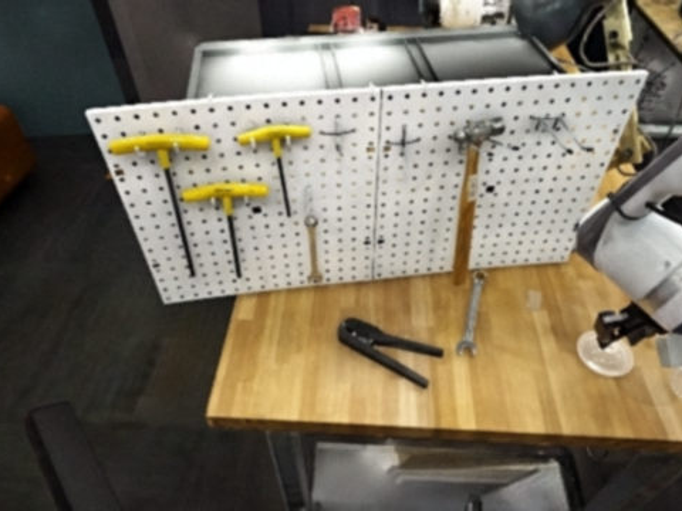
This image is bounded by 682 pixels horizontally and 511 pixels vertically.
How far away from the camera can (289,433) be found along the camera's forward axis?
88.3 cm

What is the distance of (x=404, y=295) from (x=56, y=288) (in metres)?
1.585

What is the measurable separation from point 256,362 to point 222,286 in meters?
0.171

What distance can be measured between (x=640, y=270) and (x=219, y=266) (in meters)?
0.667

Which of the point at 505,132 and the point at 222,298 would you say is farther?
the point at 222,298

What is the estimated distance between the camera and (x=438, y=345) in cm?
90.4

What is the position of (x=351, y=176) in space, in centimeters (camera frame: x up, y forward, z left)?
(12.9, 82.6, -1.8)

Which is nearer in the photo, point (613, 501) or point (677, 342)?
point (677, 342)

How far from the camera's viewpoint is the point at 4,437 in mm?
1569

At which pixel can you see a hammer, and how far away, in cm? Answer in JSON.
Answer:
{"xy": [462, 277], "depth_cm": 91.8}

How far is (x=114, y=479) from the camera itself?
147.7cm

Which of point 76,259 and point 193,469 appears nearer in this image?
point 193,469

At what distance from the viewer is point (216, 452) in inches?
60.13

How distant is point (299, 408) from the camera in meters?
0.825

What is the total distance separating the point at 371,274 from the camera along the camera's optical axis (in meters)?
0.998

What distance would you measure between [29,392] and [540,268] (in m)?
1.625

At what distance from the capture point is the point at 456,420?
80.5cm

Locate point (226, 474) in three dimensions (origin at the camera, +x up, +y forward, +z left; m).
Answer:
(-0.639, 1.480, 0.333)
